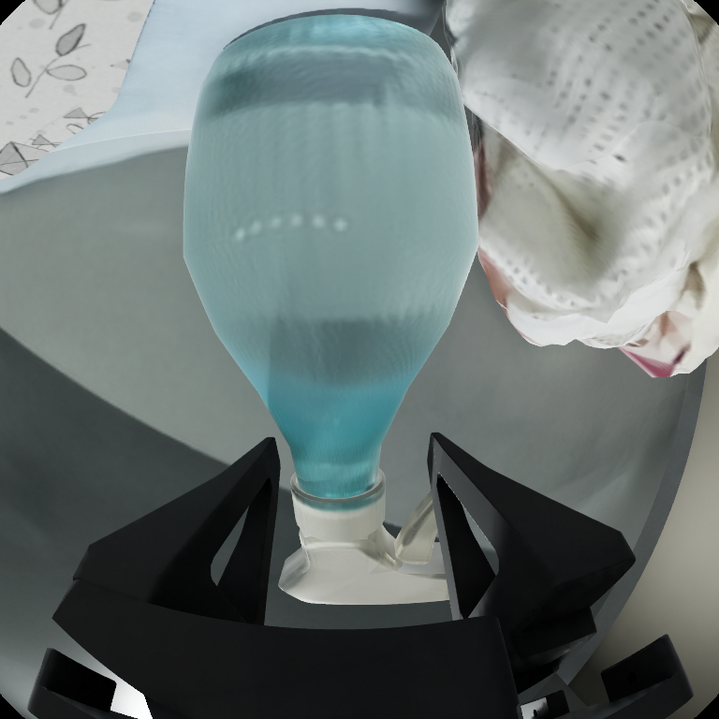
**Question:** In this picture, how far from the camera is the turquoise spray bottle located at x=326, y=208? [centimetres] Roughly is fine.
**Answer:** about 7 centimetres

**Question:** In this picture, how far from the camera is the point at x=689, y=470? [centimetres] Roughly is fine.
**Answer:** about 33 centimetres

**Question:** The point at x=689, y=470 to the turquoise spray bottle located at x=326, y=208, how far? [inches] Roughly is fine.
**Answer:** about 25 inches

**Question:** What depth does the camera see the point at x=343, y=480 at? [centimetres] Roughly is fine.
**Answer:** about 10 centimetres

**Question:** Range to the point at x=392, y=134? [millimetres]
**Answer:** about 70 millimetres

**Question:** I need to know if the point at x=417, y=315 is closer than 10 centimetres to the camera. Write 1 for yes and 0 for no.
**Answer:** 1

